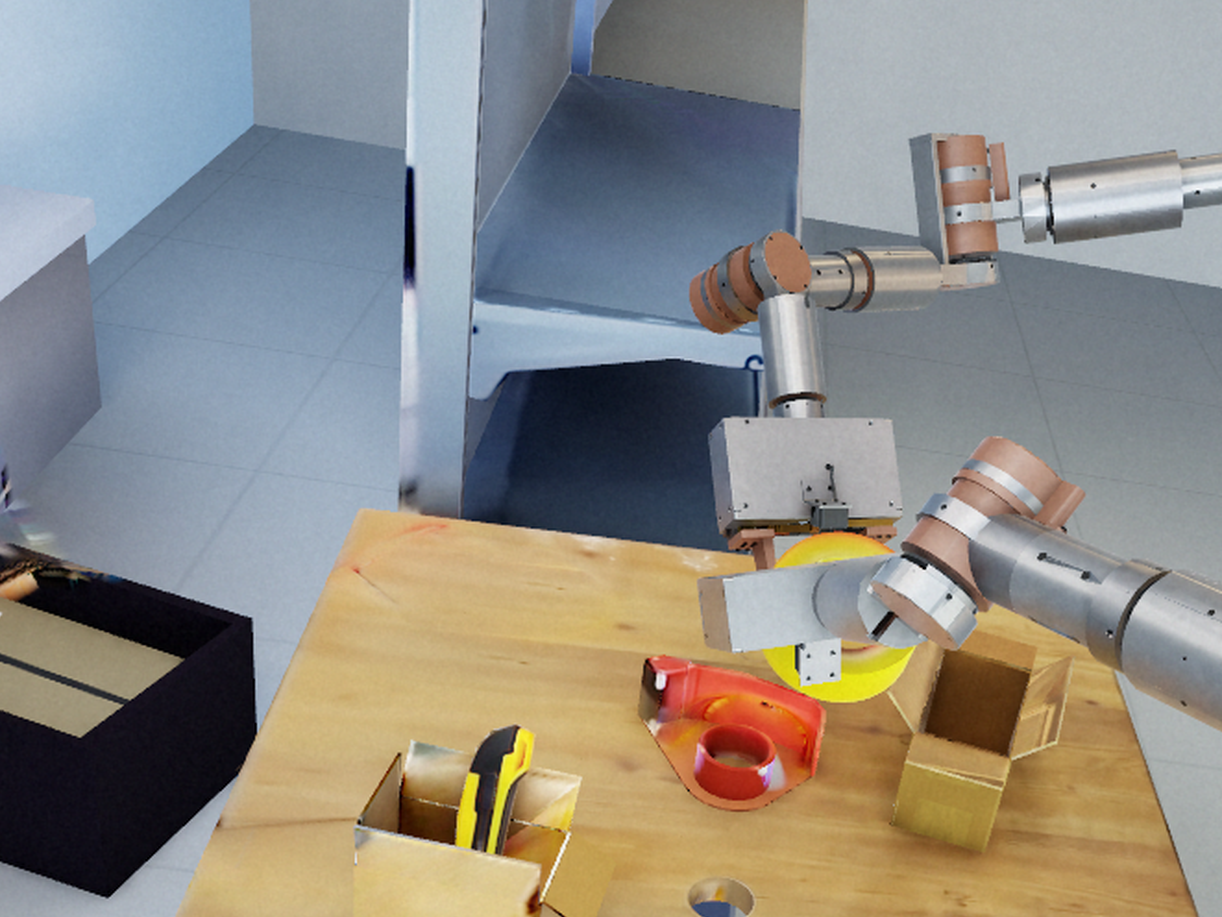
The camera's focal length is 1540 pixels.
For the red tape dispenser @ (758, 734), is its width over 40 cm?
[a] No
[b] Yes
a

